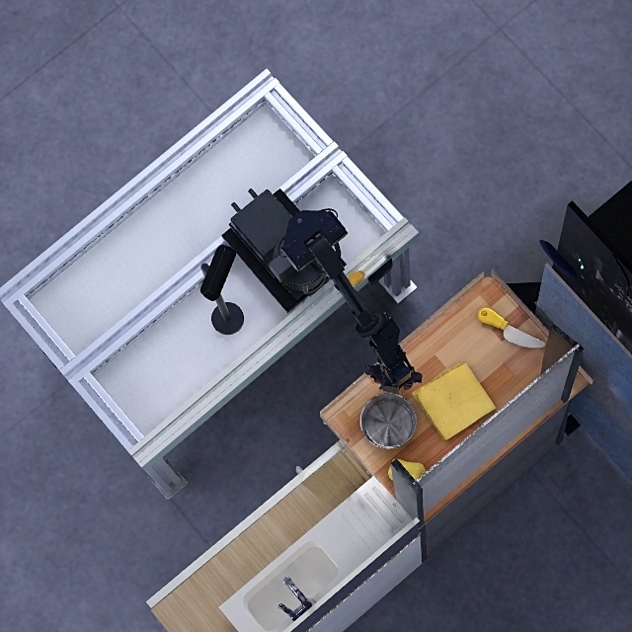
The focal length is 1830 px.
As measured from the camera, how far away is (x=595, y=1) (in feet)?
13.166

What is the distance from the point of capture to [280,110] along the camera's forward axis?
11.261 ft

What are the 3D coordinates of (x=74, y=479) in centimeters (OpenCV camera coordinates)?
(-50.3, 34.1, 382.4)

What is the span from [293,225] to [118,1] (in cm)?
132.3

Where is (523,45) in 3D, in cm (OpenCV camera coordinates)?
(45.3, -58.9, 399.8)

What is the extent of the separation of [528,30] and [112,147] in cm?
94.5

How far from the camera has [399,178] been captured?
3941mm

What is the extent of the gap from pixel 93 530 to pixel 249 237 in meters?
0.837

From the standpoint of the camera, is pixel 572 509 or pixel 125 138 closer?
pixel 572 509

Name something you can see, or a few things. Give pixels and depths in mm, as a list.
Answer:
- silver pan [376, 421]: 3273 mm
- white kitchen cabinet [216, 550]: 3316 mm
- toy knife [533, 342]: 3287 mm
- yellow square slab [457, 411]: 3262 mm

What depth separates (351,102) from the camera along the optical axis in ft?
13.095

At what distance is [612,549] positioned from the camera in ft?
12.197

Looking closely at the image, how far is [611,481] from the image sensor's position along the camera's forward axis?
147.71 inches

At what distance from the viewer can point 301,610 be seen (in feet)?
10.245

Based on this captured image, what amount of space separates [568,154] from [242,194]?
0.846 m

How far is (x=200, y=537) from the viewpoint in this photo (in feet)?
12.391

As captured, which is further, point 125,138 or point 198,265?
point 125,138

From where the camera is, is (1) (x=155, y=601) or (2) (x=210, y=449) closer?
(1) (x=155, y=601)
